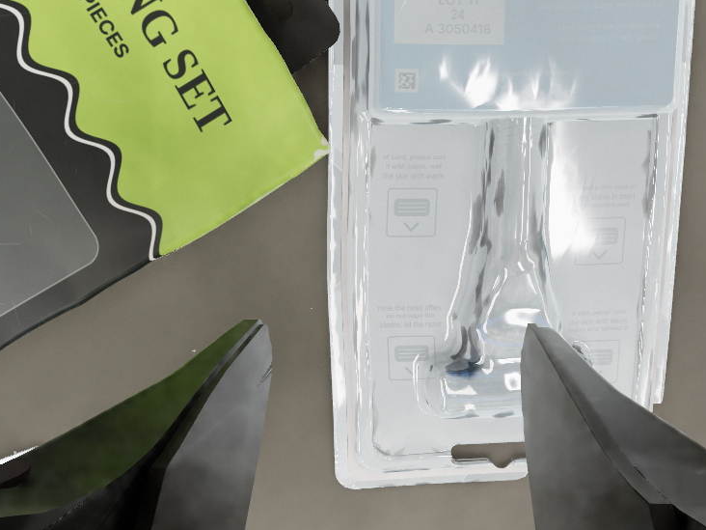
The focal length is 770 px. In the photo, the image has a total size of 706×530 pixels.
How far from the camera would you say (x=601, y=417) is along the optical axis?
10.1cm

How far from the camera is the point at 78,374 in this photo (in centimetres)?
22.9

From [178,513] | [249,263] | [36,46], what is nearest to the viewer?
[178,513]

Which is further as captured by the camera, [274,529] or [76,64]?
[274,529]

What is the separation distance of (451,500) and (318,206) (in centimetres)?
10.5

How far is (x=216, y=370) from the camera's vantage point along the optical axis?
12.0cm

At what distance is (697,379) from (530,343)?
13.2cm

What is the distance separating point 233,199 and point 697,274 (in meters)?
0.153

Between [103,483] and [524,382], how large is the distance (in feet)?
0.301

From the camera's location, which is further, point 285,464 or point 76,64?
point 285,464

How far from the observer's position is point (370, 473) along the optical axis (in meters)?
0.239

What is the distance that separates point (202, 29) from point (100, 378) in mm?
115

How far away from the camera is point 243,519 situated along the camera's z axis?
0.136m

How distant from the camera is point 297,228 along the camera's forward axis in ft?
0.743

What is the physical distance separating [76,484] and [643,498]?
0.057 meters

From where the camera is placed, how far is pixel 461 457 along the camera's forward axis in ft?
0.800

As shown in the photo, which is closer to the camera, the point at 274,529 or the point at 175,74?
the point at 175,74

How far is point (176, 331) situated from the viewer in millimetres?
229

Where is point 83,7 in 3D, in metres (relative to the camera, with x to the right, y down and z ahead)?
(-0.057, -0.054, 0.162)

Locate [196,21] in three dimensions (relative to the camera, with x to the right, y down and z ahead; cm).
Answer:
(-3.3, -5.2, 16.5)

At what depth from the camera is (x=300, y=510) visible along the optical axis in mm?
243

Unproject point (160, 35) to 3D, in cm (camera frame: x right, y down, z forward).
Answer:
(-4.1, -4.9, 16.5)

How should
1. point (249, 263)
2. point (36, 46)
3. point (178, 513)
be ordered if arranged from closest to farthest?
point (178, 513)
point (36, 46)
point (249, 263)
